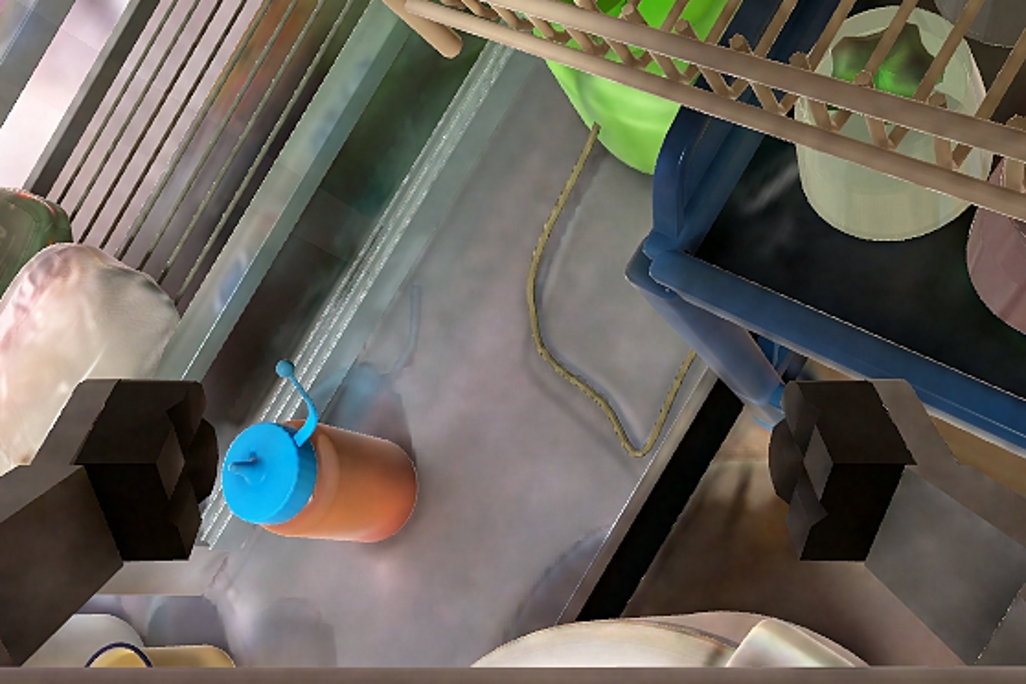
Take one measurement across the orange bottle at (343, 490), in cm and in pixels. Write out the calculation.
Physical size ≈ 6.8 cm
Edge pixels: (332, 538), (358, 434)
Size in pixels = √((358 − 332)² + (538 − 434)²) = 107 px
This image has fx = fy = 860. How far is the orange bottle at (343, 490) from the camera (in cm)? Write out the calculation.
Depth = focal length × physical size ÷ size in pixels = 860 × 6.8 ÷ 107 = 54.7 cm
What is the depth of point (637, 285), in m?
0.338
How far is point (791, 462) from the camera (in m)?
0.113
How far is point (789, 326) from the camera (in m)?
0.295
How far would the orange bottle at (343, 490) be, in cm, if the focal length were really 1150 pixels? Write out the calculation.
Depth = focal length × physical size ÷ size in pixels = 1150 × 6.8 ÷ 107 = 73.1 cm
